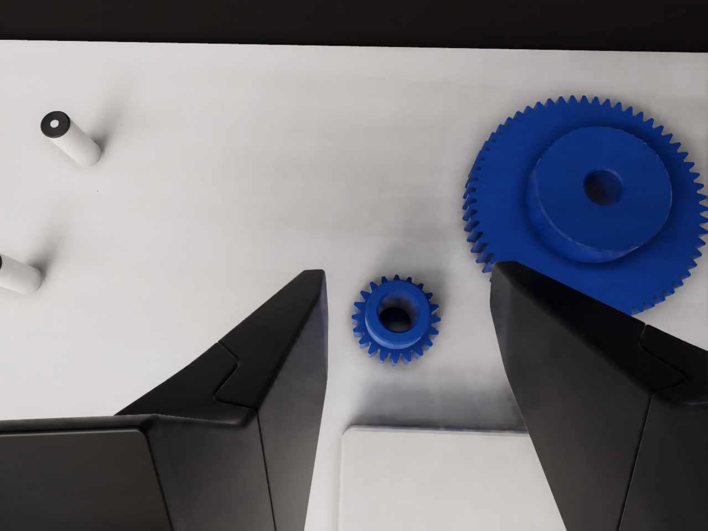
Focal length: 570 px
the depth at the blue disc @ column 575, row 189? Tell me briefly.
=> Estimated at 14.0cm.
Hey, which is nearer the camera, the surface at column 589, row 375 or the surface at column 475, row 383? Tell me briefly.
=> It's the surface at column 589, row 375.
Guess how far the surface at column 213, row 294 is from the lens. Tell me briefly.
=> Estimated at 15.6cm.
Quick sanity check: the surface at column 341, row 469 more than 30cm out from the camera? (yes/no)
=> No.
